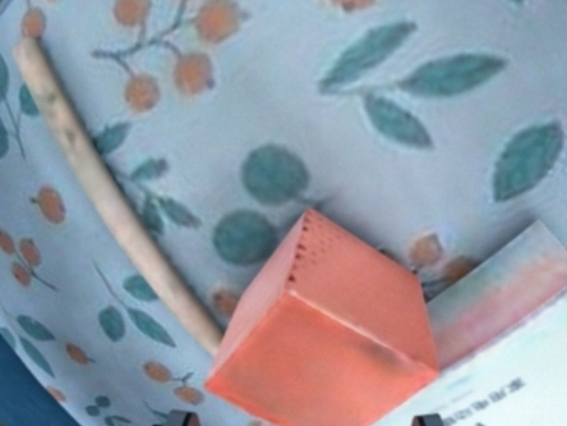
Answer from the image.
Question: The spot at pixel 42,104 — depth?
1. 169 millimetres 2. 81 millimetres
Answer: 1.

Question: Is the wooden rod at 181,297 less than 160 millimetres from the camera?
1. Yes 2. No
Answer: 2.

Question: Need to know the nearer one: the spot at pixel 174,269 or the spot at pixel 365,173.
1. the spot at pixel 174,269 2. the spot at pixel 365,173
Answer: 2.

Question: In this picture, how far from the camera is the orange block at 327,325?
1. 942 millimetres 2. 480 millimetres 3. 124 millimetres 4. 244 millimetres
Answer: 3.

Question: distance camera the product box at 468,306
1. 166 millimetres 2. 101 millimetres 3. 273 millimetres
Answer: 1.

